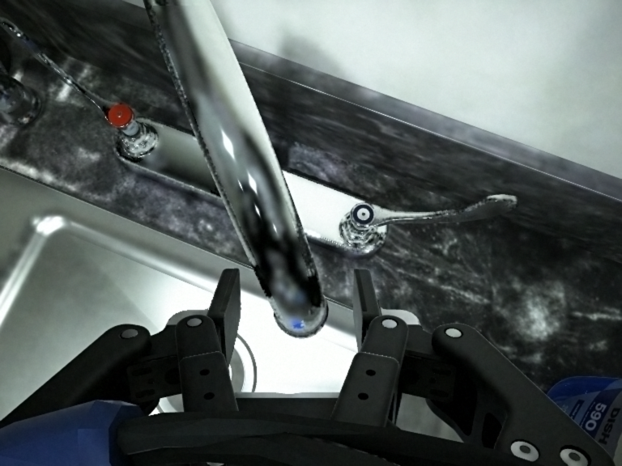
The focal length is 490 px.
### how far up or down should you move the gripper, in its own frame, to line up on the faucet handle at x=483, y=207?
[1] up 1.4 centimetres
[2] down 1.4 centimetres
2

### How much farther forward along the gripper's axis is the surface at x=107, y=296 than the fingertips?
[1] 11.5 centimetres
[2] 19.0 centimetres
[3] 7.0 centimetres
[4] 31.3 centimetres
4

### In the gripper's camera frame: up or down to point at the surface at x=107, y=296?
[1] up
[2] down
2

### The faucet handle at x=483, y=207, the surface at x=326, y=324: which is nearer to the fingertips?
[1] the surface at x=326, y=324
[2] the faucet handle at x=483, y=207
2

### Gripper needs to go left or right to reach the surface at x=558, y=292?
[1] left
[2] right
2

